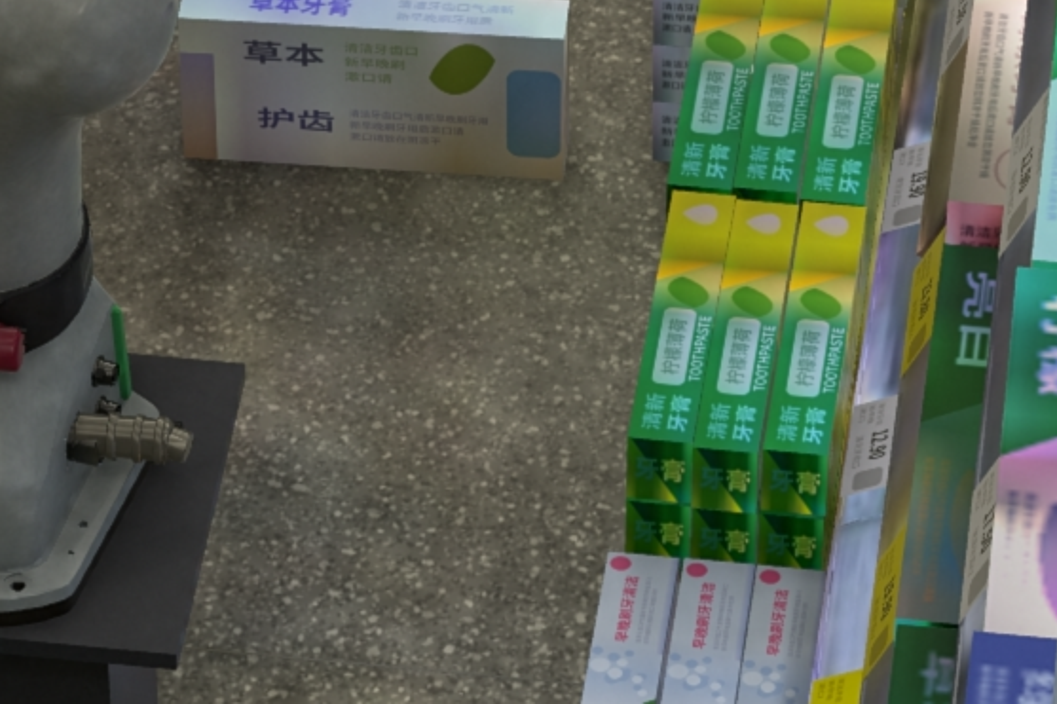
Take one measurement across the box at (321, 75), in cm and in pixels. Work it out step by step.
Real span ≈ 24.9 cm
Opposite edges: (180, 68), (568, 89)
Span in pixels = √((568 - 180)² + (89 - 68)²) = 389 px
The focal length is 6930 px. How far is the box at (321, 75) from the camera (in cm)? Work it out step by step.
Depth = focal length · real span / span in pixels = 6930 · 24.9 / 389 = 443.6 cm
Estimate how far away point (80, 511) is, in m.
3.766
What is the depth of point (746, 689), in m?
3.974
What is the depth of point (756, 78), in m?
4.248
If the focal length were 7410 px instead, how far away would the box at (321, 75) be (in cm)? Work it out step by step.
Depth = focal length · real span / span in pixels = 7410 · 24.9 / 389 = 474.3 cm
